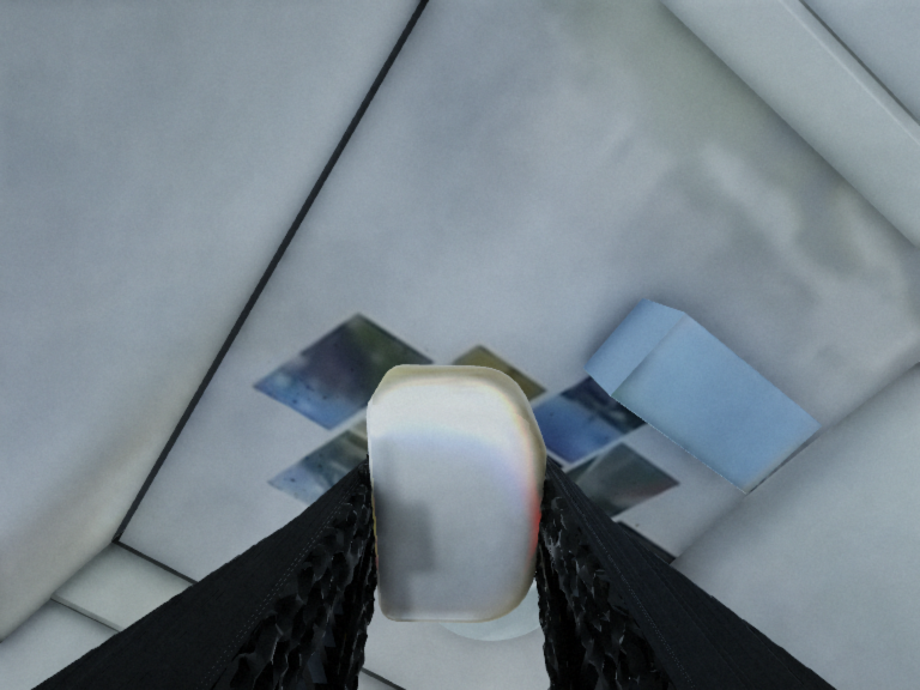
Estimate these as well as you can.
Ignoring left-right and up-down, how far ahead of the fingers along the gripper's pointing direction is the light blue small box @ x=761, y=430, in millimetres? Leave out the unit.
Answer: 27
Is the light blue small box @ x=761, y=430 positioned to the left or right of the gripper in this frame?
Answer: right
